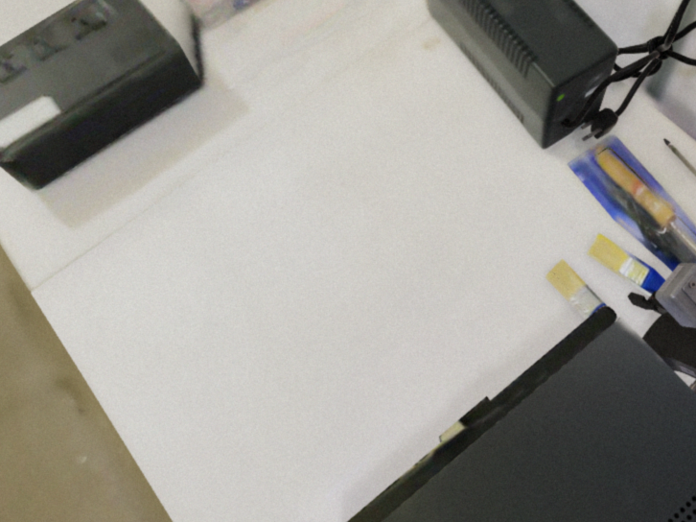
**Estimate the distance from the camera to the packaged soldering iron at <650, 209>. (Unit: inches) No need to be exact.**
34

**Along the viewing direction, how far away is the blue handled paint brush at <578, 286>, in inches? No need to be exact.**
34

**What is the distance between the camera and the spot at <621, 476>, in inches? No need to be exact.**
25

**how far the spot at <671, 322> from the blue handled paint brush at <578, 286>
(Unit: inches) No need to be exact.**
5

